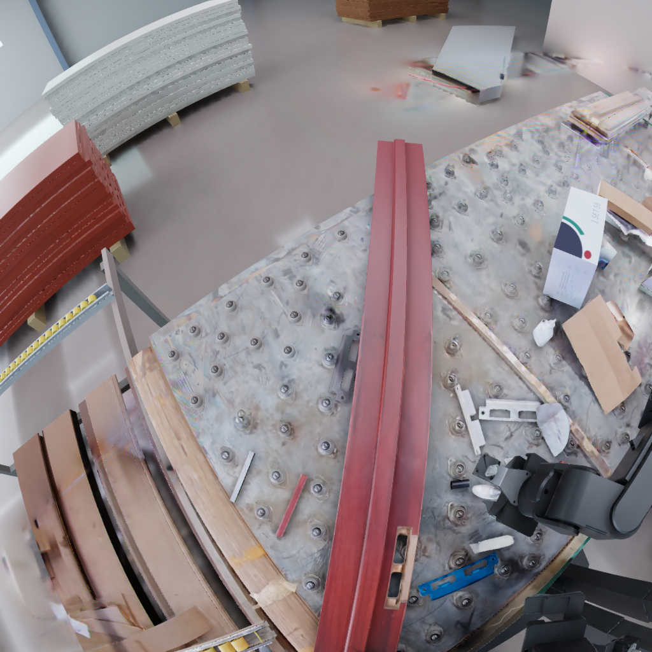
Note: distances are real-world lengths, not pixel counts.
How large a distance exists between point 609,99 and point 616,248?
116.0 cm

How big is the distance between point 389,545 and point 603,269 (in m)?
0.799

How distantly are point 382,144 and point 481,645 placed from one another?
3.941ft

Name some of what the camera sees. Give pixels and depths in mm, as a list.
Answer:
- dark strike plate [339,370]: 615 mm
- white wrapped blade [476,547]: 444 mm
- white printed carton [578,269]: 516 mm
- long red frame board [401,251]: 666 mm

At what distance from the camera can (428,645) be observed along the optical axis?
1.216 ft

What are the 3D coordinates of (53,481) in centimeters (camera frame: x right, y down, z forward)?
(-130.6, 74.4, 113.6)

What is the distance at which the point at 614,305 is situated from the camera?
1.876 ft

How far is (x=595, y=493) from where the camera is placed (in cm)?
24.6

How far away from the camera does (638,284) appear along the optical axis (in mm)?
619

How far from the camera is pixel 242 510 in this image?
51.9 cm

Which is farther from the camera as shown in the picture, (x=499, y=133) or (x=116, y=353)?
(x=116, y=353)

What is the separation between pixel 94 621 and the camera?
30.89 inches

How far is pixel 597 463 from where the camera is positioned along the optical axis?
1.501 ft

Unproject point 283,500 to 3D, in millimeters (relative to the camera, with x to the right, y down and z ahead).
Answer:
(-72, 297, 523)

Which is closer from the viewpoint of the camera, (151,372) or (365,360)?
(365,360)

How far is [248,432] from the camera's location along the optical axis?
1.912 feet

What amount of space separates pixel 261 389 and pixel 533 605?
21.61 inches

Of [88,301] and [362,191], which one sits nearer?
[88,301]
